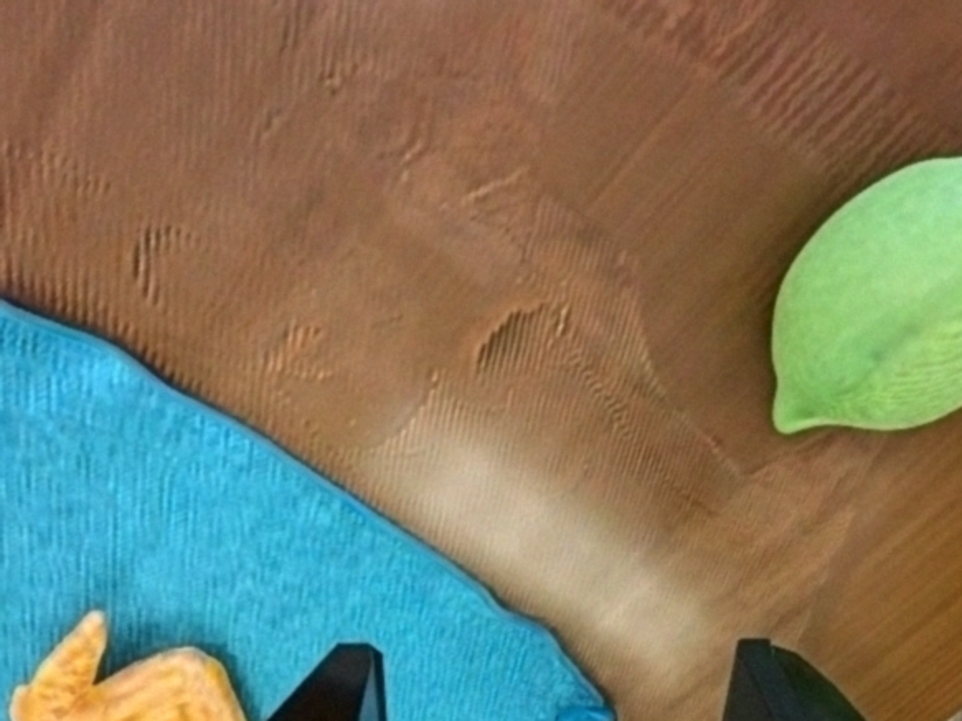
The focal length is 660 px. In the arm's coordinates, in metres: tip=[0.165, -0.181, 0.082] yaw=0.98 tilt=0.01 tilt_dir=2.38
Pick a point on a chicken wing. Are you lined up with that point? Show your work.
Chicken wing: pixel (175, 703)
Going straight down, the gripper lands at: (543, 493)
Gap right in the image ≈ -0.094 m
Gap up in the image ≈ -0.051 m
Image right, in the arm's axes = (cos(yaw), sin(yaw)) = (cos(0.98), sin(0.98)) = (0.557, 0.830)
Image up, in the arm's axes = (-sin(yaw), cos(yaw)) = (-0.830, 0.557)
Move = gap right × image right + gap up × image up = -0.094 × (0.557, 0.830) + (-0.051) × (-0.830, 0.557) = (-0.010, -0.106) m
Target = tip + move = (0.165, -0.181) + (-0.010, -0.106) = (0.155, -0.287) m
Distance to move = √((-0.010)² + (-0.106)²) = 0.106 m
Lined up (within 0.02 m)? 0.106 ≥ 0.02, so no
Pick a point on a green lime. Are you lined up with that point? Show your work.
Green lime: pixel (952, 317)
Going straight down, the gripper lands at: (543, 493)
Gap right in the image ≈ 0.068 m
Gap up in the image ≈ 0.055 m
Image right, in the arm's axes = (cos(yaw), sin(yaw)) = (cos(0.98), sin(0.98)) = (0.557, 0.830)
Image up, in the arm's axes = (-sin(yaw), cos(yaw)) = (-0.830, 0.557)
Move = gap right × image right + gap up × image up = 0.068 × (0.557, 0.830) + 0.055 × (-0.830, 0.557) = (-0.008, 0.087) m
Target = tip + move = (0.165, -0.181) + (-0.008, 0.087) = (0.157, -0.094) m
Distance to move = √((-0.008)² + 0.087²) = 0.087 m
Lined up (within 0.02 m)? 0.087 ≥ 0.02, so no
